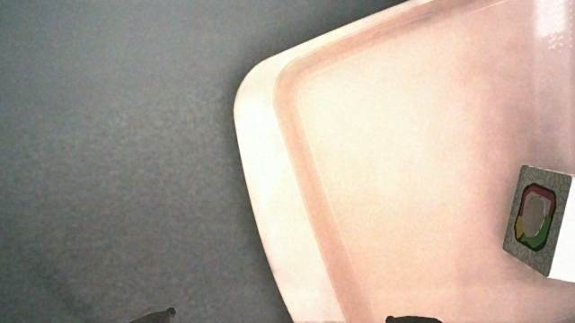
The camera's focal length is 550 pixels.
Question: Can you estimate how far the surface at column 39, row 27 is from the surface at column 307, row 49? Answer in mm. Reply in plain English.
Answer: In the real scene, the surface at column 307, row 49 and the surface at column 39, row 27 are separated by 104 mm, point to point.

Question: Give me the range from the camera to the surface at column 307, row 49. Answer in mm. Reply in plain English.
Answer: The estimated depth of the surface at column 307, row 49 from the camera is 202 mm.

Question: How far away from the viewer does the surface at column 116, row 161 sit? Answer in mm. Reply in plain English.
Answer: As far as I can tell, the surface at column 116, row 161 is 218 mm from the camera.

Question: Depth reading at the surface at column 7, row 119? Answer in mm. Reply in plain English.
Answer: The surface at column 7, row 119 is at a depth of 216 mm.

